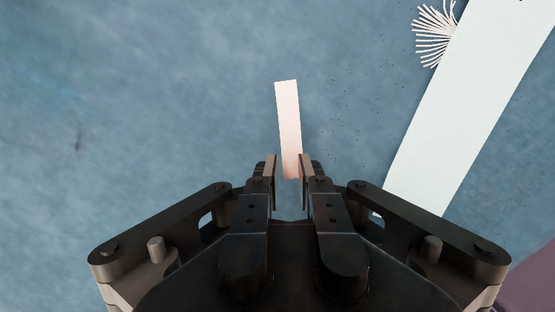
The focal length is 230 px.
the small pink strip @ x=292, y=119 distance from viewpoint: 0.160 m
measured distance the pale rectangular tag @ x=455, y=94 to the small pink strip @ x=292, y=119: 0.146 m
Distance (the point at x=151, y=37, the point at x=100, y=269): 0.201 m
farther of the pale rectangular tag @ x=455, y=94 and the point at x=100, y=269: the pale rectangular tag @ x=455, y=94
